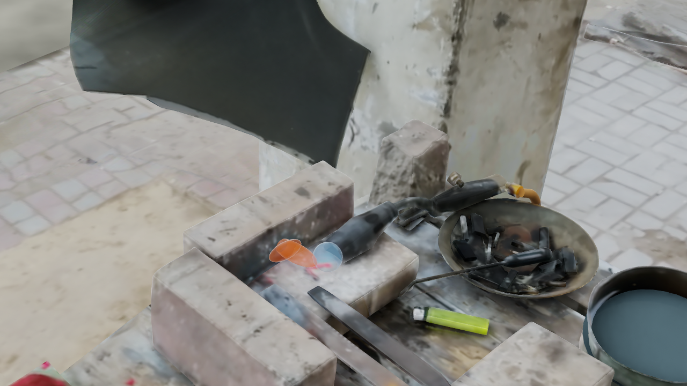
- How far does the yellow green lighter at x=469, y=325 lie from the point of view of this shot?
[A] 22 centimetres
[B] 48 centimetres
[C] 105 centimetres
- [C] 105 centimetres
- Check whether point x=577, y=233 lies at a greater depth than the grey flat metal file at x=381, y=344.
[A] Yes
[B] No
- [A] Yes
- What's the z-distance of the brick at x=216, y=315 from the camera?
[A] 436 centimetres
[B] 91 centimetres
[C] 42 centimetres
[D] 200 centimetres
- [B] 91 centimetres
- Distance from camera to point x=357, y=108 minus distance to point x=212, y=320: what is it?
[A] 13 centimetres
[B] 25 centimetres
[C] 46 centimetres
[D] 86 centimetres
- [C] 46 centimetres
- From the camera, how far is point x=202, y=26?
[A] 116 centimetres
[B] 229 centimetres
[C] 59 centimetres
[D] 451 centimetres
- [A] 116 centimetres
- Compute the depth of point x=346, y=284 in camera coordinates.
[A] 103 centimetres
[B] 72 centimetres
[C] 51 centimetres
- [A] 103 centimetres
